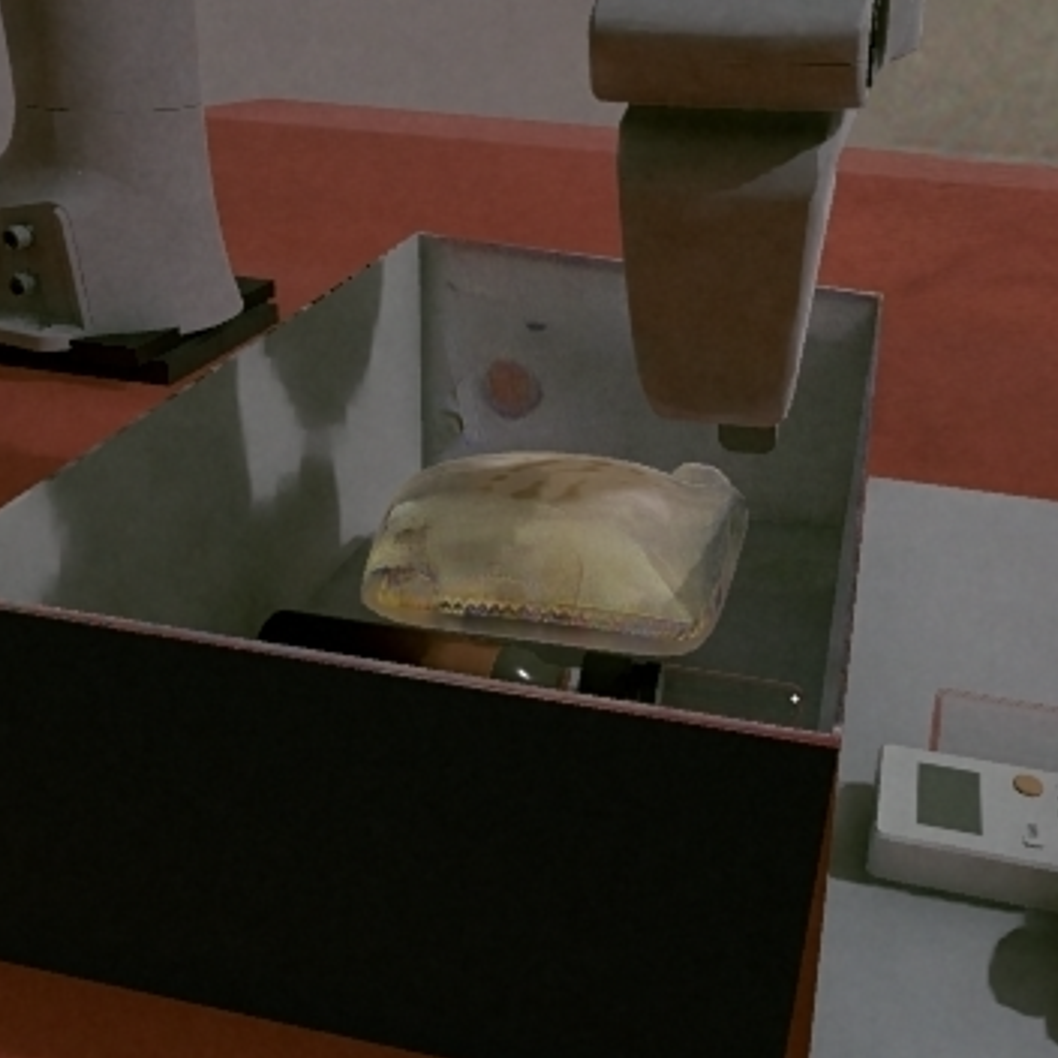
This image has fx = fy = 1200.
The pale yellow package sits 19 inches from the camera.
